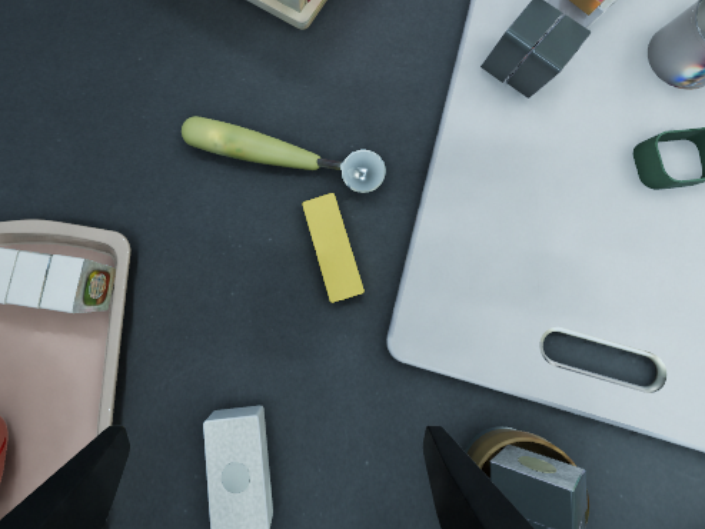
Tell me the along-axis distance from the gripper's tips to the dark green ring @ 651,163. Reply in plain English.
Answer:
In the gripper's forward direction, the gap from the tips to the dark green ring @ 651,163 measures 6.6 inches.
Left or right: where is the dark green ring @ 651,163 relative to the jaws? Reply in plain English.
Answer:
For alignment with the dark green ring @ 651,163, the direction of travel is right.
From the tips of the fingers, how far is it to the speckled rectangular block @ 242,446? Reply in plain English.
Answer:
The speckled rectangular block @ 242,446 lies roughly 5.6 inches from the fingertips.
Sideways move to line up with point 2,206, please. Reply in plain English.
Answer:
Laterally, point 2,206 lies away from the gripper tips by 9.0 inches left.
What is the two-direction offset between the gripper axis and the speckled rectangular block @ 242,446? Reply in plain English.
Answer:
The sideways and vertical offset from the gripper's axis to the speckled rectangular block @ 242,446 is 1.3 inches left and 4.5 inches down.
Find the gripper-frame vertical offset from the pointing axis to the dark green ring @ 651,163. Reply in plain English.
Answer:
Aligning the fingers with the dark green ring @ 651,163, as seen in the wrist camera, takes a vertical move of 1.9 inches up.
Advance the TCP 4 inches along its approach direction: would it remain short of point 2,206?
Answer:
yes
